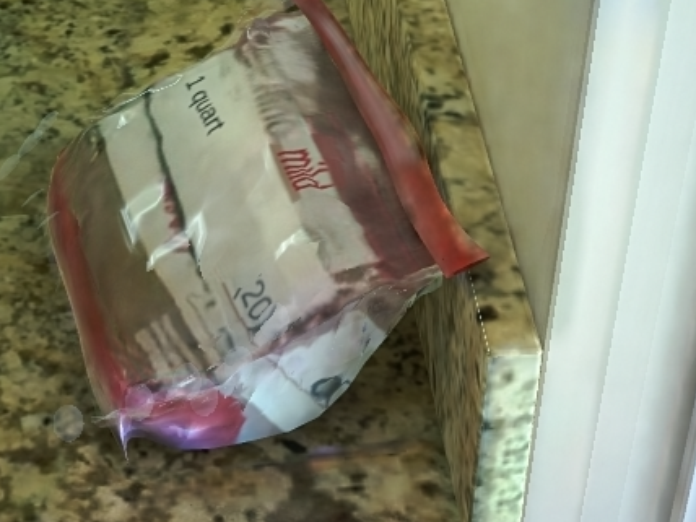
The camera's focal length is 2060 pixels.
pixel 223,272 camera distance (centimetres): 76.0
range offset pixel 31,217 behind pixel 516,430 (centimetres): 16.6
the clear plastic bag located at 241,265–pixel 516,430 distance (centimetres): 12.1
